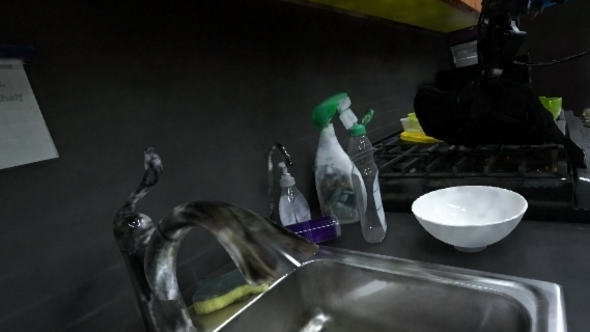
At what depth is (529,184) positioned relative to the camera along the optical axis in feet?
1.575

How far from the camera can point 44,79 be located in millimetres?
477

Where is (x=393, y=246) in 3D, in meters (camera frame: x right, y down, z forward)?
(0.191, 0.148, 0.536)

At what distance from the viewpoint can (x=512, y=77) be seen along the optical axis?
1.097m

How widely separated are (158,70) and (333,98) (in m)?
0.313

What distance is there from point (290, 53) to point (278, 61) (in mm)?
54

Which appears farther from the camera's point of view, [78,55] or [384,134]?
[384,134]

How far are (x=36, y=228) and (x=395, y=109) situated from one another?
1112 mm

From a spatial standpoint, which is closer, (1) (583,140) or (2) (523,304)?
(2) (523,304)

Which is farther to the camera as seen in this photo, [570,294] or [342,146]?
[342,146]

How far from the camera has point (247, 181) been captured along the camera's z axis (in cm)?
69.4

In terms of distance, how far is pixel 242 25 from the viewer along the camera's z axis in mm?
701

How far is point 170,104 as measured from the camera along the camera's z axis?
0.589 meters

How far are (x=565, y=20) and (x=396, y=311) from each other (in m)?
1.775

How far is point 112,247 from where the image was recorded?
1.702 feet

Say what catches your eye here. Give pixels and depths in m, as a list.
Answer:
- black cloth [477,125]: 0.567 m
- faucet spout [251,251]: 0.238 m
- clear dish soap bottle [375,212]: 0.547 m
- white bowl [462,220]: 0.511 m

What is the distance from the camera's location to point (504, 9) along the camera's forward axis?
0.465m

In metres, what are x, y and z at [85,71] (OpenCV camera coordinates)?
(-0.278, -0.131, 0.508)
